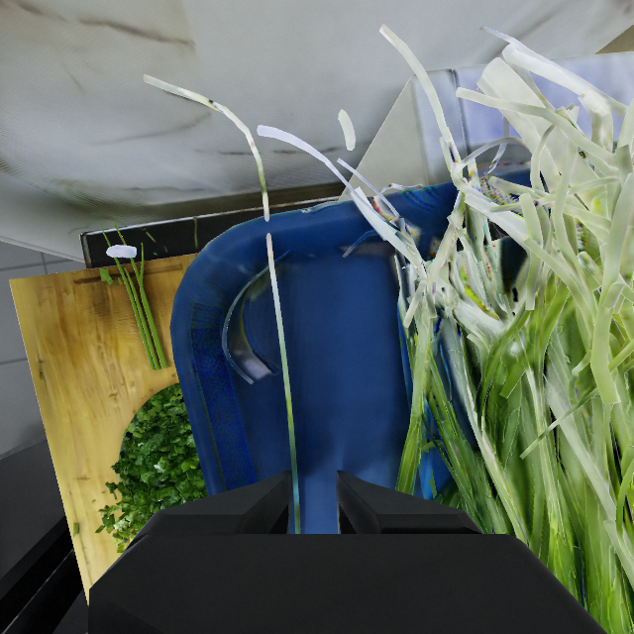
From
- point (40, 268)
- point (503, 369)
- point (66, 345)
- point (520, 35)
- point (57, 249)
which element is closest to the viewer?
point (503, 369)

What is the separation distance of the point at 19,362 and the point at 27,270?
0.333 m

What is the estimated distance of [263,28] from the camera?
0.663 feet

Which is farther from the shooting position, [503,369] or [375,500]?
[503,369]

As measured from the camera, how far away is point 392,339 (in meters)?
0.134

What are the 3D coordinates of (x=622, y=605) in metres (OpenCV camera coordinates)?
(0.099, 0.093, 0.096)

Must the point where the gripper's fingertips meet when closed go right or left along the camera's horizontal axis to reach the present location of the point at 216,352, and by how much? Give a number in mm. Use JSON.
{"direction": "left", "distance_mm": 40}

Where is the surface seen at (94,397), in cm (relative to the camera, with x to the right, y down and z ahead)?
(-24.3, 8.8, 32.6)

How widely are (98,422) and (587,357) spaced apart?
0.411m

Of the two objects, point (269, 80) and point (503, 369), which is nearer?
point (503, 369)

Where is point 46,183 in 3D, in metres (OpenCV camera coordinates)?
(-0.315, -0.155, 0.348)

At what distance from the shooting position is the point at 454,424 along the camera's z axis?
125 millimetres

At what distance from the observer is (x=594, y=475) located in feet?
0.318

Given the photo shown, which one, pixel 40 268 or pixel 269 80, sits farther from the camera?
pixel 40 268

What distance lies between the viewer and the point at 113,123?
0.877 feet

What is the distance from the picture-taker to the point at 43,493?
89.8 centimetres

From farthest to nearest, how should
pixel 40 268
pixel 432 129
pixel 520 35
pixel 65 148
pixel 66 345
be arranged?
pixel 40 268 > pixel 66 345 > pixel 65 148 > pixel 520 35 > pixel 432 129

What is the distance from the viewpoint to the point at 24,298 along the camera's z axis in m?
0.314

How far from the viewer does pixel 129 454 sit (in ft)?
1.017

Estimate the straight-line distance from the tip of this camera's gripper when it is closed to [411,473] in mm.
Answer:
41

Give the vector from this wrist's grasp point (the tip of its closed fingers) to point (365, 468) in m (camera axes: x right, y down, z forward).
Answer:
(0.023, -0.003, 0.009)

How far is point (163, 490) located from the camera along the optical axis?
0.997 ft

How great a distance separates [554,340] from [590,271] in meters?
0.039

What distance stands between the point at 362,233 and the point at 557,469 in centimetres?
11.3

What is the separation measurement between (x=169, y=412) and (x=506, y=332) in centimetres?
31.1

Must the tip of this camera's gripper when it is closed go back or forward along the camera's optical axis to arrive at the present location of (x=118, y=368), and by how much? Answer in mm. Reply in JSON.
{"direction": "forward", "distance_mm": 204}

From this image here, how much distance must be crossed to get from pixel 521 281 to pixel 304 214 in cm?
8.5
